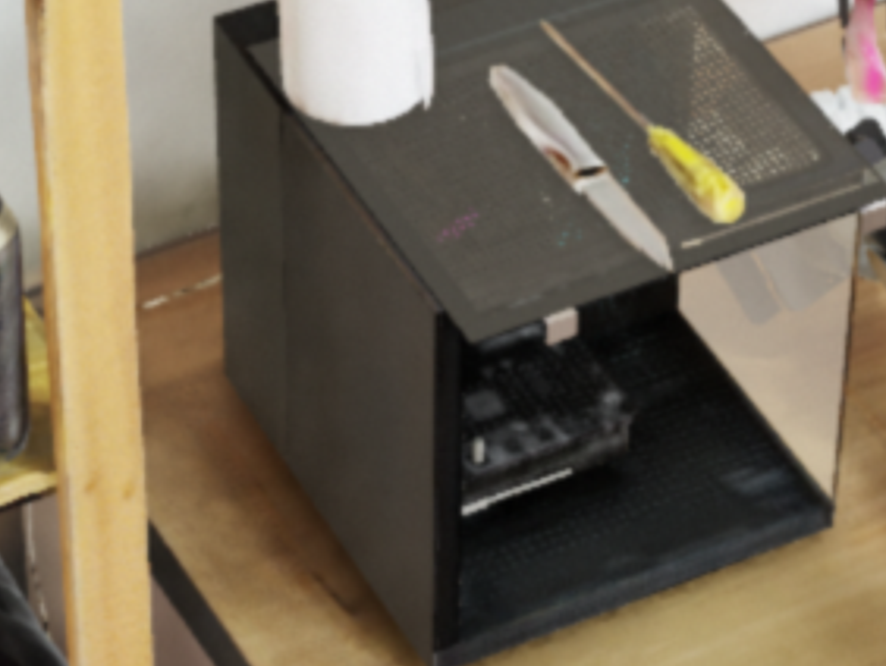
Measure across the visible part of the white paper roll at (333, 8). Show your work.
Actual size ~ 8.2 cm
Edge pixels: (279, 12), (427, 2)
Size in the image = sqrt((427 - 279)**2 + (12 - 2)**2) = 148 px
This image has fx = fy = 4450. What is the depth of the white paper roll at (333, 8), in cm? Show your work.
Depth = focal length * actual size / size in the image = 4450 * 8.2 / 148 = 246.6 cm
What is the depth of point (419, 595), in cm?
252.3
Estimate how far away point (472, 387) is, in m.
2.608
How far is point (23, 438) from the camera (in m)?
2.450
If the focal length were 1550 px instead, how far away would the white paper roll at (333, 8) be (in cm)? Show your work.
Depth = focal length * actual size / size in the image = 1550 * 8.2 / 148 = 85.9 cm
